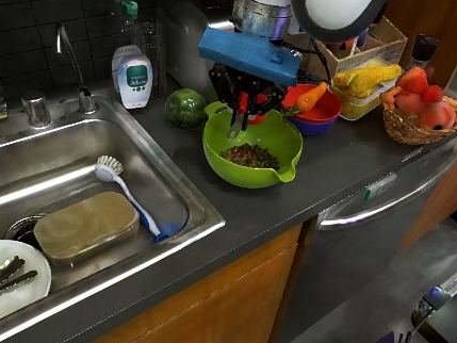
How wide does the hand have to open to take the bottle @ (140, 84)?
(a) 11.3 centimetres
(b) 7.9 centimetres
b

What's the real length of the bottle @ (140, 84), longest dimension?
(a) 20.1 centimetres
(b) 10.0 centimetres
a

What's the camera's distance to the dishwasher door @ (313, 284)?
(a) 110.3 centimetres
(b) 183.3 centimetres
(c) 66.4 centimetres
a

